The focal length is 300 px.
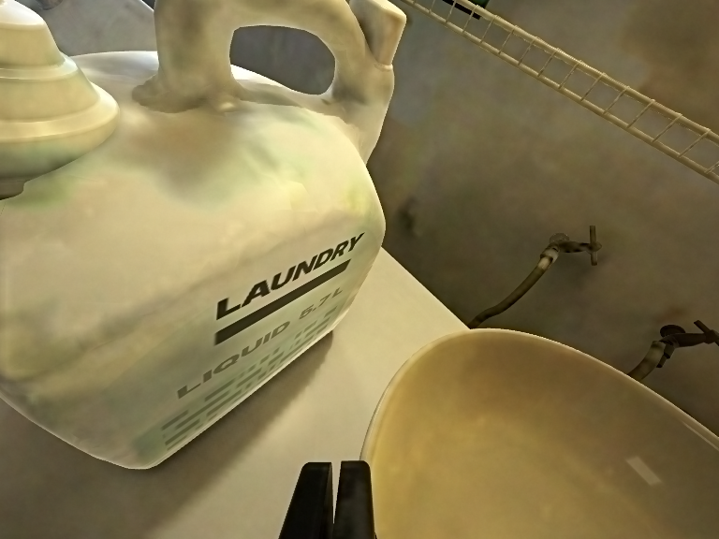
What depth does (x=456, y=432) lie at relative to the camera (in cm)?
12.1

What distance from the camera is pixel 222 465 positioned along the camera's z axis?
0.216m

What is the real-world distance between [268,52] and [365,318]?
0.812 metres

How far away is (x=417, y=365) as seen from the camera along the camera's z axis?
0.317 feet

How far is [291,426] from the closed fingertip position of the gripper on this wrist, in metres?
0.204

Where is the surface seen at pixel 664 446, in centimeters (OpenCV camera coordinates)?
(11.2, 6.5, 10.9)

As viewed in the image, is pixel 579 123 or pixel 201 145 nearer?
pixel 201 145

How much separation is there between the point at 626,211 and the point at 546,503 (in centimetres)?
52.4

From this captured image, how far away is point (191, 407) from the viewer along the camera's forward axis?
0.164 m

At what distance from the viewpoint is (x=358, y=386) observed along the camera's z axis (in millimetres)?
293

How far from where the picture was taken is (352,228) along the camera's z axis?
0.500 ft

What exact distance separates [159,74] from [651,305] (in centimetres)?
68.9

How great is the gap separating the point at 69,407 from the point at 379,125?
20.6cm

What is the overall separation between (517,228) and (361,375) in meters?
0.448

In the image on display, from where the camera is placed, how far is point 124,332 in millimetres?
87

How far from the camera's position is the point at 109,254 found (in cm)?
8.6

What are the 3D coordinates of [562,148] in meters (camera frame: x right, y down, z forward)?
(0.331, -0.198, 0.482)

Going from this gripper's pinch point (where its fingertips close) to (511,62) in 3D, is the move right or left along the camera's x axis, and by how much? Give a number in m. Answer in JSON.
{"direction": "right", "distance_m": 0.172}

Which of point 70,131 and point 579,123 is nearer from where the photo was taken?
point 70,131

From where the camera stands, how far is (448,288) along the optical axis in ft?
2.377

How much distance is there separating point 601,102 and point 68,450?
698mm

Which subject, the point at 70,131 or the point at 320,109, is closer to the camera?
the point at 70,131

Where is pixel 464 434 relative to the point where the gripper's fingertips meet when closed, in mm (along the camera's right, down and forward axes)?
(49, 14, 55)

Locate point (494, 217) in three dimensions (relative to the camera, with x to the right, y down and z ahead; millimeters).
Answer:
(271, -104, 591)

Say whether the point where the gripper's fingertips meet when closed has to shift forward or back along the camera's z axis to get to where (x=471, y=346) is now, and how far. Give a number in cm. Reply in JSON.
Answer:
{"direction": "forward", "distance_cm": 4.9}

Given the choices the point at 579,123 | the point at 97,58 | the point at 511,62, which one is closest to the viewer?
the point at 97,58

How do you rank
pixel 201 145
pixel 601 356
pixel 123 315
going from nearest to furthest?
pixel 123 315 < pixel 201 145 < pixel 601 356
